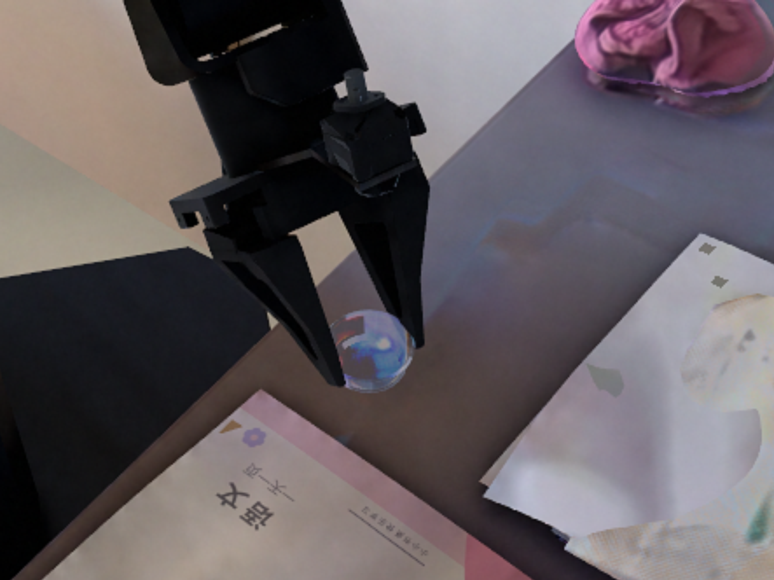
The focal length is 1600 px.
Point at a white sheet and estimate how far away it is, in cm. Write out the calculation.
Location: (670, 467)
Edges: (594, 348), (745, 475)
Size in the image = sqrt((745 - 594)^2 + (475 - 348)^2) = 197 px
Physical size: about 9.9 cm
Distance from the camera = focal length * physical size / size in the image = 1600 * 9.9 / 197 = 80.4 cm
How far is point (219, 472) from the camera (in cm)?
78.2
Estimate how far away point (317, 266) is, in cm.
175.5
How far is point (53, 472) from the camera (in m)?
1.416
